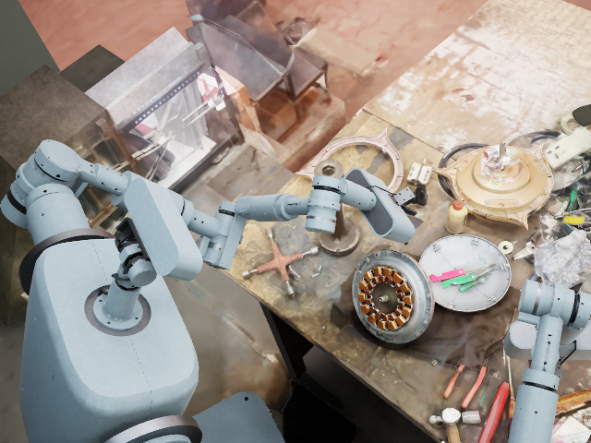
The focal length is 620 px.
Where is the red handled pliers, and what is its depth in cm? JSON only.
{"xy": [465, 402], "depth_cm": 124.6}
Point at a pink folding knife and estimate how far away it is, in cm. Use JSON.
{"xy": [462, 271], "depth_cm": 139.9}
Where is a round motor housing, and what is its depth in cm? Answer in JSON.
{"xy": [389, 304], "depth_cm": 132.1}
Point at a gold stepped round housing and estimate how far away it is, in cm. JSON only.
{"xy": [500, 192], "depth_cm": 144.6}
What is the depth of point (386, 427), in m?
2.09
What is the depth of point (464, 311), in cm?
133.0
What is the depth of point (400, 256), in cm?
131.5
